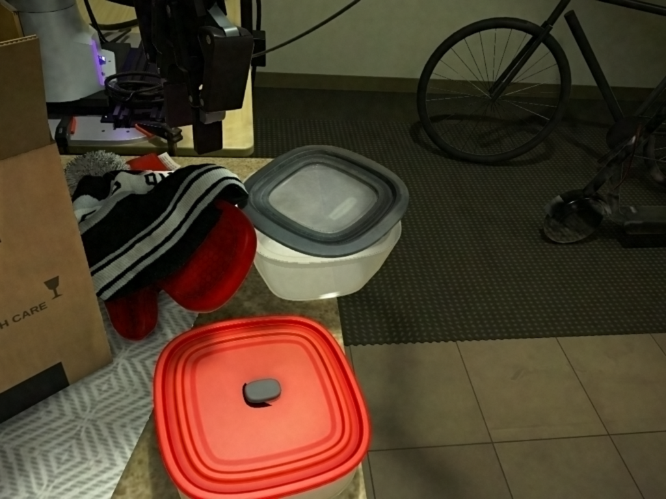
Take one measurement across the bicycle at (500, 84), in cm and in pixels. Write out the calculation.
Physical size ≈ 64.8 cm
Edges: (484, 18), (518, 155)
Size in pixels = √((518 − 484)² + (155 − 18)²) = 141 px
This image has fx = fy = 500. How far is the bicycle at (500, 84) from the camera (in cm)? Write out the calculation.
Distance from the camera = focal length × physical size ÷ size in pixels = 500 × 64.8 ÷ 141 = 229.8 cm
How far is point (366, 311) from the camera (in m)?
1.682
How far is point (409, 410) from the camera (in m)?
1.424
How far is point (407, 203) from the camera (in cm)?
55.7
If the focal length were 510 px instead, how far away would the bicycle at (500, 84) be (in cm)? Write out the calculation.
Distance from the camera = focal length × physical size ÷ size in pixels = 510 × 64.8 ÷ 141 = 234.4 cm
